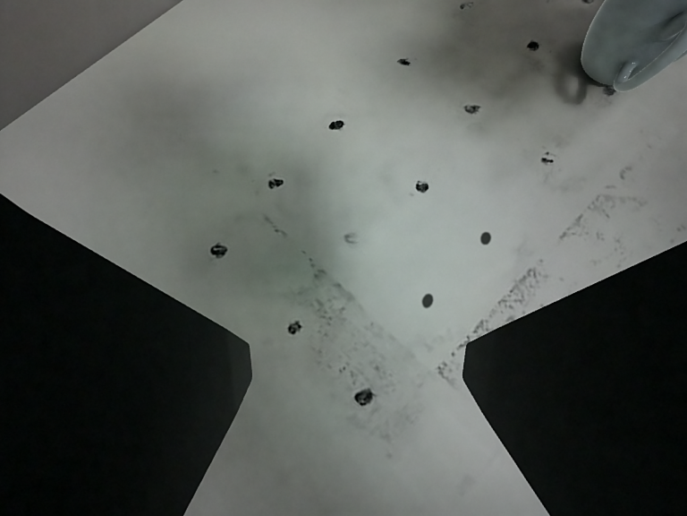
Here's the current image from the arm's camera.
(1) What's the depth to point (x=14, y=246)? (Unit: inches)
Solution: Relative to the camera, point (x=14, y=246) sits at a depth of 1.0 in.
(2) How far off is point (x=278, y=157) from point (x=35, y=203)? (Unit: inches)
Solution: Taking depth into account, point (x=35, y=203) and point (x=278, y=157) are 7.2 in apart.
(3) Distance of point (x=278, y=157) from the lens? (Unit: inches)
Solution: The estimated depth of point (x=278, y=157) from the camera is 9.1 in.
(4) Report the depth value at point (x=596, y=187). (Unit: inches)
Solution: Measured from the camera, point (x=596, y=187) is 8.8 in away.
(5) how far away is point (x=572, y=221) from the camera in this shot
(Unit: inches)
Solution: The distance between the lens and point (x=572, y=221) is 8.6 in.
